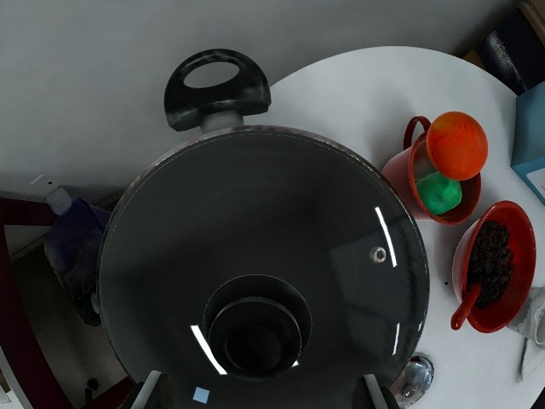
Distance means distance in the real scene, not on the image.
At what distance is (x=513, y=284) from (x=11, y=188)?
1141 millimetres

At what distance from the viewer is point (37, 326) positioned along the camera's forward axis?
3.101ft

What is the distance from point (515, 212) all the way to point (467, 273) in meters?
0.10

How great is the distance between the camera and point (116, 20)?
0.27m

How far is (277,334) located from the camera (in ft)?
0.34

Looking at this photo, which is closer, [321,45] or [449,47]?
[321,45]

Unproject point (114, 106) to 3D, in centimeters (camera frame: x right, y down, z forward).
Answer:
(-35.6, -22.0, 46.7)

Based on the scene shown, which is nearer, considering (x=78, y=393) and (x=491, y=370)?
(x=491, y=370)

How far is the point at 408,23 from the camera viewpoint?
21.10 inches

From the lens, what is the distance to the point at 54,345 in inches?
36.96

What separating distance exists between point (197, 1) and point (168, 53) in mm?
127

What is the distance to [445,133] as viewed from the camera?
0.529 ft

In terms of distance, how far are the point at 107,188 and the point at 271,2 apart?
876mm

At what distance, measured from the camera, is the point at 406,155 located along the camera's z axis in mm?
212

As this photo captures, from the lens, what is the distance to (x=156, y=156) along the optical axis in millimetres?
820

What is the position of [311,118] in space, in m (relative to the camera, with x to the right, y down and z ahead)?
(0.044, -0.099, 0.276)

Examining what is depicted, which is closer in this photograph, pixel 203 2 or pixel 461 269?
pixel 461 269
